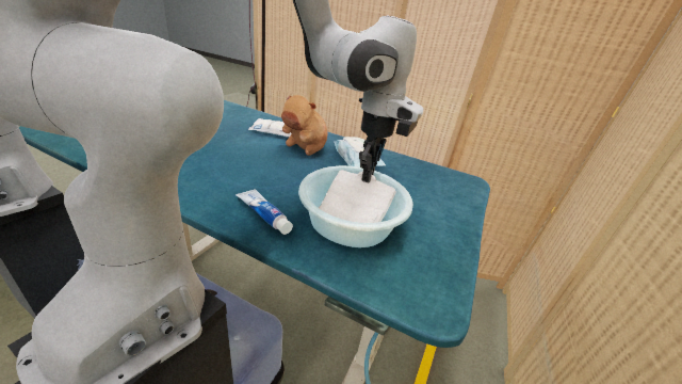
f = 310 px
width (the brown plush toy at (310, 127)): 6in.
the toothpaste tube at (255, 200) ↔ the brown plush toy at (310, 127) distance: 14in.
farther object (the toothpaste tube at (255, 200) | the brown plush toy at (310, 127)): The brown plush toy.
